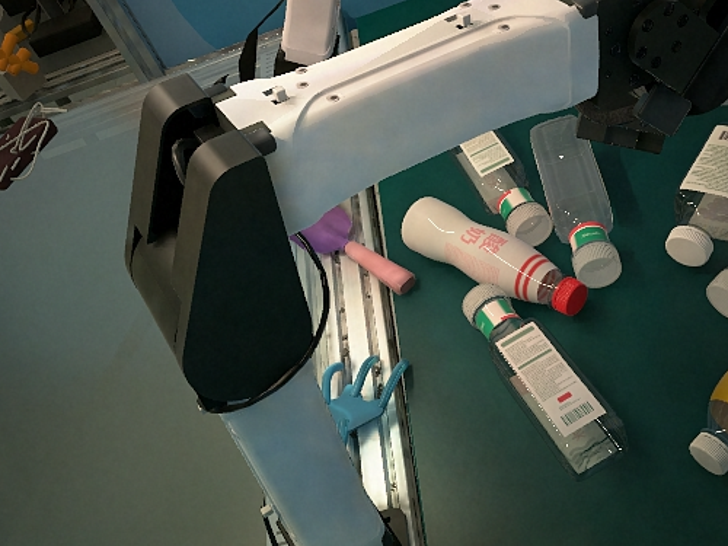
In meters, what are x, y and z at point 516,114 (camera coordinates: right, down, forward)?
(0.075, -0.078, 0.442)

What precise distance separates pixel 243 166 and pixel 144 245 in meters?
0.104

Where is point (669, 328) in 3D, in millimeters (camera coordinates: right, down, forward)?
(267, 48, 783)

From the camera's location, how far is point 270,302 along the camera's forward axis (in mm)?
406

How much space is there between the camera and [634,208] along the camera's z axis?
88.6cm

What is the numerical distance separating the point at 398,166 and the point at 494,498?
399 mm

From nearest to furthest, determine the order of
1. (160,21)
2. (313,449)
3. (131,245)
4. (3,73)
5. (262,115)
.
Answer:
(262,115) < (131,245) < (313,449) < (160,21) < (3,73)

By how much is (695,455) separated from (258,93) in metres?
0.450

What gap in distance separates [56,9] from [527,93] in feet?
4.613

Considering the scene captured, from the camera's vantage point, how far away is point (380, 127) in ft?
1.340

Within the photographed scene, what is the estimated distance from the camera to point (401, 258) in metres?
0.953

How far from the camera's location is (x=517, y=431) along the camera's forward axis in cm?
76.9

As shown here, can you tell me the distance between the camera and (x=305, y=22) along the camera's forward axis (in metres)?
0.958

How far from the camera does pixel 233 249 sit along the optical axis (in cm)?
38.1

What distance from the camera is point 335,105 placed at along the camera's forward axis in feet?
1.294

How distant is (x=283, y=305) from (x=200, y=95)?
101mm

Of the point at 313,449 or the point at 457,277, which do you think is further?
the point at 457,277

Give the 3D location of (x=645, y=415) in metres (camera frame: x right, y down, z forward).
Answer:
(0.232, 0.117, 0.737)

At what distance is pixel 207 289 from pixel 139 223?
7.5 cm

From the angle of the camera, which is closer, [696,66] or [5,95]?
[696,66]

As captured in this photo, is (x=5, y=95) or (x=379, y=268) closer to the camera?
(x=379, y=268)

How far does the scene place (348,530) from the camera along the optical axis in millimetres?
559

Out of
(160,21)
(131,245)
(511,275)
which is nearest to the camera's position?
(131,245)
